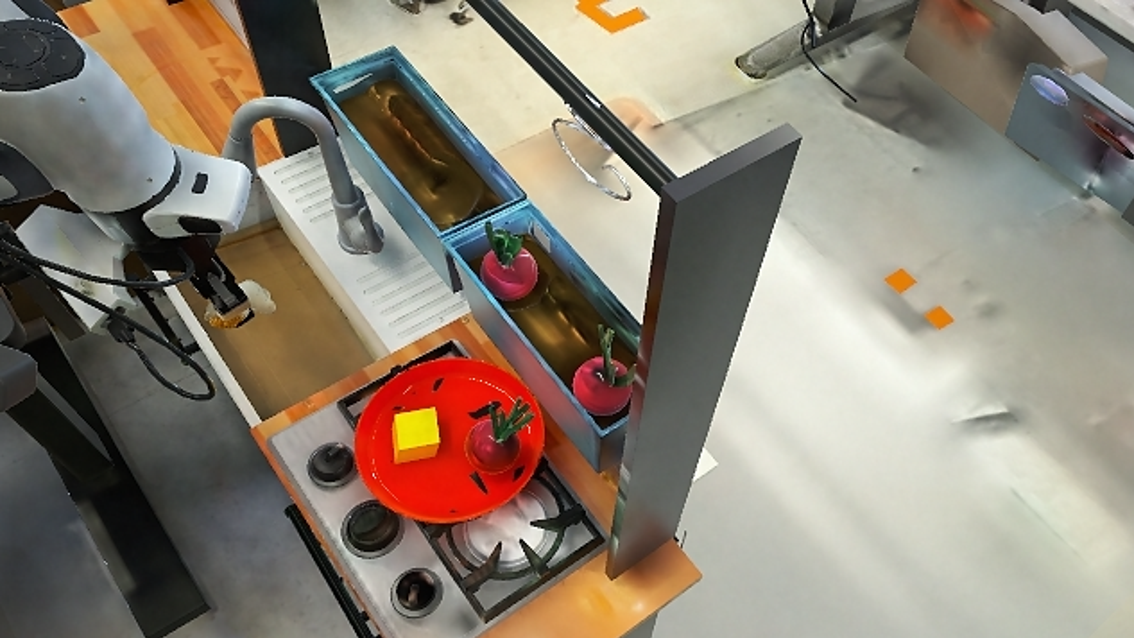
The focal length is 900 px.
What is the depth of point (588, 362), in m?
0.83
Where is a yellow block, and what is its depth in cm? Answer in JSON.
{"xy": [420, 432], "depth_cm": 87.7}
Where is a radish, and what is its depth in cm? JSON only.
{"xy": [489, 454], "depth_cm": 85.7}
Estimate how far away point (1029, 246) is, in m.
1.97
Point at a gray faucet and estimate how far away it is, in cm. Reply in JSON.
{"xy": [242, 146], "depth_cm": 89.6}
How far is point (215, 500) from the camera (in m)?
1.47
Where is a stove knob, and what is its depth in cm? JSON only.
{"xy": [366, 534], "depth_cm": 85.2}
